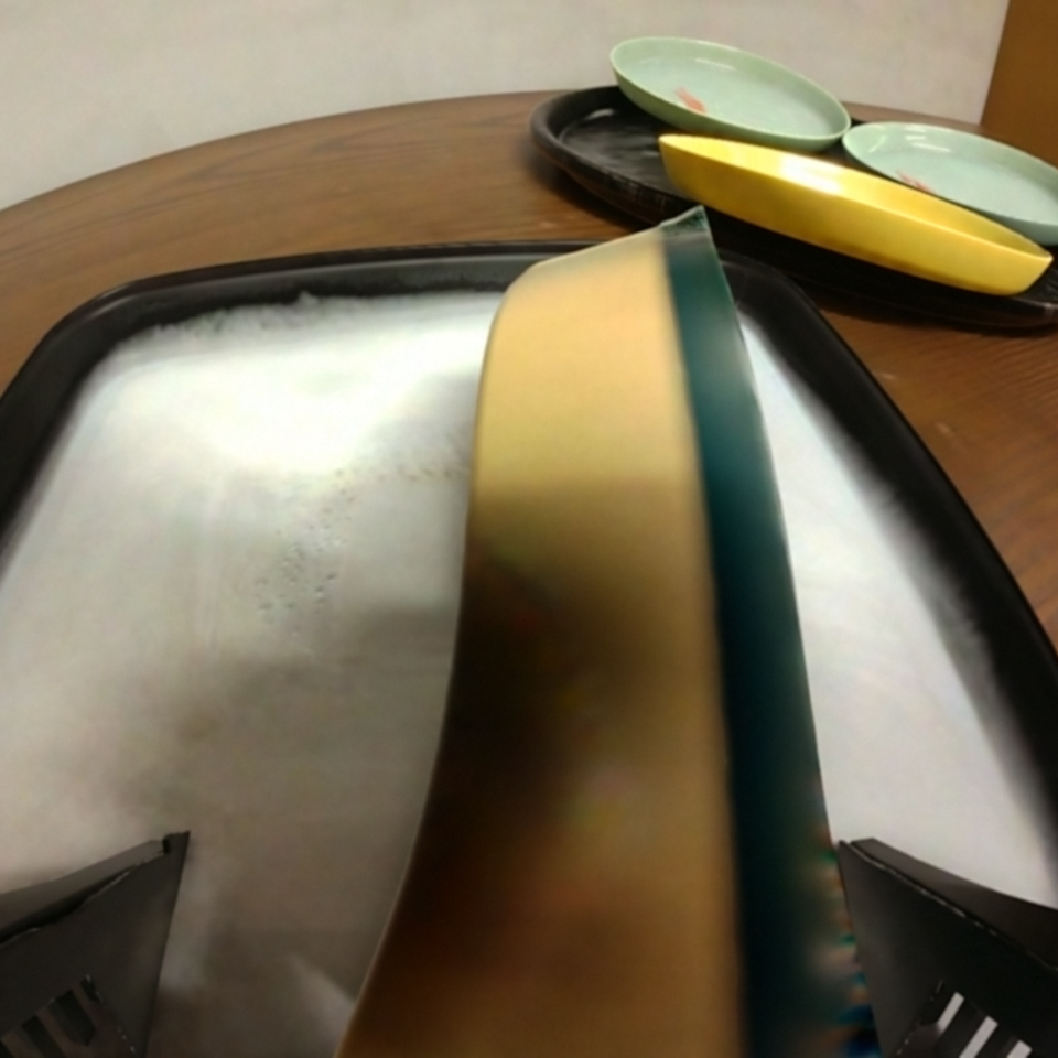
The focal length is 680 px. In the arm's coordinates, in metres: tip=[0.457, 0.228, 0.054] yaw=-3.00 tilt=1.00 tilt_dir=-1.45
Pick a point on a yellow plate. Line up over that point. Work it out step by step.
Yellow plate: at (776, 186)
Spot straight below the gripper: (515, 892)
Offset right in the picture: about 0.085 m
Offset up in the picture: about 0.196 m
Picture right, in the arm's axes = (cos(yaw), sin(yaw)) = (cos(-3.00), sin(-3.00)) = (-0.990, -0.141)
Picture up, in the arm's axes = (-sin(yaw), cos(yaw)) = (0.141, -0.990)
Move = offset right * picture right + offset up * picture up = 0.085 * (-0.990, -0.141) + 0.196 * (0.141, -0.990) = (-0.057, -0.206) m
Target = tip + move = (0.457, 0.228) + (-0.057, -0.206) = (0.400, 0.022) m
Distance to move = sqrt((-0.057)^2 + (-0.206)^2) = 0.214 m
Lined up before moving (within 0.02 m)? 0.214 >= 0.02, so no
